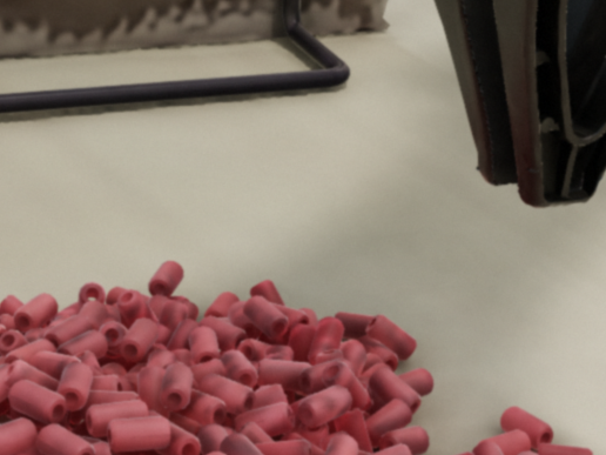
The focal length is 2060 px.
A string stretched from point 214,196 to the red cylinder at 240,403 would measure 146 mm.
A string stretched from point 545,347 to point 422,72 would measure 197 mm.
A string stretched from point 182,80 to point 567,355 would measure 183 mm.
